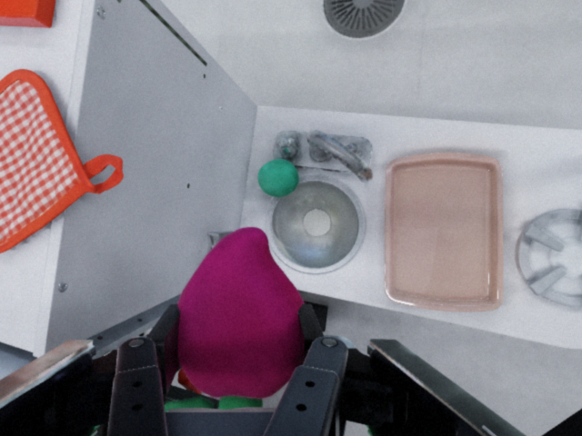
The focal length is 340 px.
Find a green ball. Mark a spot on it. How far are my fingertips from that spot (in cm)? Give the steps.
Where the fingertips would meet: pixel (241, 322), depth ≈ 16.3 cm
Green ball: pixel (274, 183), depth ≈ 52.3 cm
Ahead = object depth − fingertip depth = 52.3 − 16.3 = 36.0 cm
Right of the fingertips ≈ 2.7 cm
Down from the fingertips ≈ -8.1 cm
Straight-line distance = √(ahead² + right² + down²) = √(36.0² + 2.7² + (-8.1)²) = 37.0 cm
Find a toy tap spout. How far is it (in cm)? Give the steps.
Position in the image: (360, 168)
Opposite edges: (307, 135), (373, 175)
Apparent span = √((373 − 307)² + (175 − 135)²) = 77 px
Real span ≈ 9.6 cm
Depth = focal length × real span ÷ apparent span = 340 × 9.6 ÷ 77 = 42.4 cm
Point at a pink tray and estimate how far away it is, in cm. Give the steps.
Position in the image: (425, 245)
Opposite edges: (444, 152), (444, 311)
Apparent span = 311 − 152 = 159 px
Real span ≈ 22.2 cm
Depth = focal length × real span ÷ apparent span = 340 × 22.2 ÷ 159 = 47.5 cm
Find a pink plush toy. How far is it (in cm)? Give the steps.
Position in the image: (243, 302)
Opposite edges: (180, 315), (299, 328)
Apparent span = √((299 − 180)² + (328 − 315)²) = 120 px
Real span ≈ 5.0 cm
Depth = focal length × real span ÷ apparent span = 340 × 5.0 ÷ 120 = 14.2 cm
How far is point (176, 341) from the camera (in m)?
0.140
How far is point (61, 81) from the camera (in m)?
0.237
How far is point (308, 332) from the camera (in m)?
0.128
